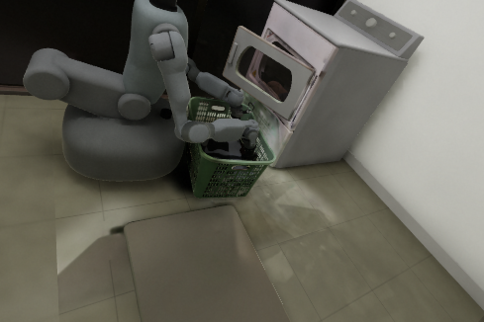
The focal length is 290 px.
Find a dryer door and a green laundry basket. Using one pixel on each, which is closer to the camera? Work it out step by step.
Dryer door: pixel (258, 73), depth ≈ 181.9 cm
Green laundry basket: pixel (204, 168), depth ≈ 139.2 cm
Compare the depths: 139.2 < 181.9
Closer: green laundry basket
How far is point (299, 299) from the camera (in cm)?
130.5
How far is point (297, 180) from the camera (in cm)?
198.5
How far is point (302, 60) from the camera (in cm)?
172.2
